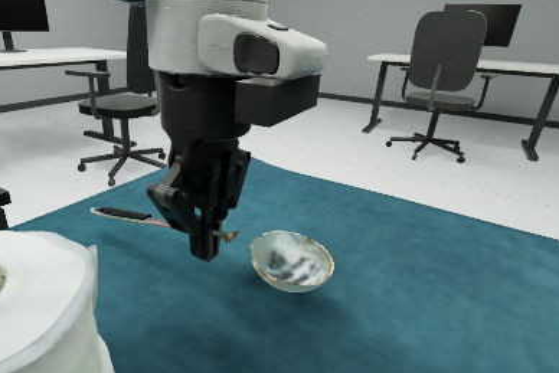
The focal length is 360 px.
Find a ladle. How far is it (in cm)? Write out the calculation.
Location: (293, 272)
Endpoints: (249, 248), (329, 275)
Size in the image = √((329 − 249)² + (275 − 248)²) = 84 px
True size ≈ 7.2 cm
Distance = focal length × true size / size in the image = 360 × 7.2 / 84 = 30.9 cm
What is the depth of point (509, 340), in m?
0.302
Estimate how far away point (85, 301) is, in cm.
18.2
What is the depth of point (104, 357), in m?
0.239
